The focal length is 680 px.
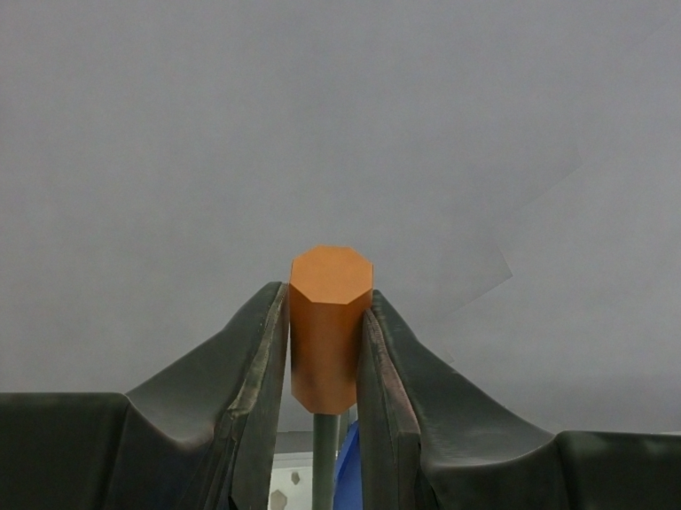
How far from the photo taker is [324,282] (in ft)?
0.424

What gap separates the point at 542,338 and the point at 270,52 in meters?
0.280

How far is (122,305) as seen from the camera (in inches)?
16.10

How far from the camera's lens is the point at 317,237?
385 millimetres

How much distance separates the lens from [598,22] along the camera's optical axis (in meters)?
0.308

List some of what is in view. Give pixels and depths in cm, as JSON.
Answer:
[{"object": "orange-handled rod", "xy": [326, 379], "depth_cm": 14.1}]

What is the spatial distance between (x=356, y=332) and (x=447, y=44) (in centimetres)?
21.3

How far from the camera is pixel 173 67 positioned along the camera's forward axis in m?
0.306

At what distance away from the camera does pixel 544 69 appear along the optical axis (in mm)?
323

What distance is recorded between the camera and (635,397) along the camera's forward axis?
1.752ft

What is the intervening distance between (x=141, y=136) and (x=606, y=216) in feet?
0.856

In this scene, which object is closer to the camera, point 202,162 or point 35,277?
point 202,162

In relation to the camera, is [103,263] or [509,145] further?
[103,263]

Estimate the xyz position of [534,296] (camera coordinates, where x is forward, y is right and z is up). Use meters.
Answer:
(0.438, 0.125, -0.027)

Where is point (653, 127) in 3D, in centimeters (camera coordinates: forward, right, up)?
(35.2, 16.2, 6.6)

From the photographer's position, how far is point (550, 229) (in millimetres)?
398

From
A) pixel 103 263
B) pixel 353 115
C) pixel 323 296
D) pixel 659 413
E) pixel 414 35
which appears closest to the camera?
pixel 323 296

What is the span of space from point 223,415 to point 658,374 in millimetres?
511
